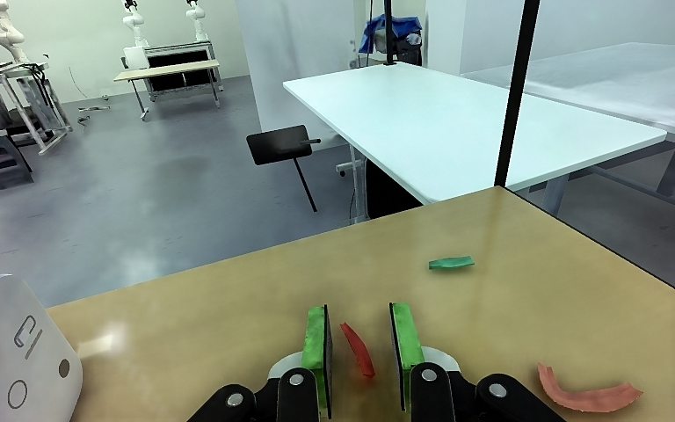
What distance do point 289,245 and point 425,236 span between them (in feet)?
0.29

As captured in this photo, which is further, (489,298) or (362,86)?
(362,86)

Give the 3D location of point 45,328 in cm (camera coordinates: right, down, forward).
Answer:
(-11.5, 4.6, 13.5)

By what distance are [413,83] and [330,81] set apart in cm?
37.5

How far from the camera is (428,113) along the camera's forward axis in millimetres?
1007

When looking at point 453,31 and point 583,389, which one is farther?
point 453,31

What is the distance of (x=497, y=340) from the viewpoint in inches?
6.14

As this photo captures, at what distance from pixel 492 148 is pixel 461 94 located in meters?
0.47

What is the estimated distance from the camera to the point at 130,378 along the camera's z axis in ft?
0.51

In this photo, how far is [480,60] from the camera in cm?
179.5

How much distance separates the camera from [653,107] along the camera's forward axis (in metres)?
1.08

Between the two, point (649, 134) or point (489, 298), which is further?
point (649, 134)

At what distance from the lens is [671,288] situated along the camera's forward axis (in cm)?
17.2

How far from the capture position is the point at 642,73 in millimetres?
1428

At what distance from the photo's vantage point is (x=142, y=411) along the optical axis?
142 mm

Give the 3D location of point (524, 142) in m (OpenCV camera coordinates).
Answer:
(0.420, -0.153, 0.774)

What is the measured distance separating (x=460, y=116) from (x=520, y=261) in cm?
85.4
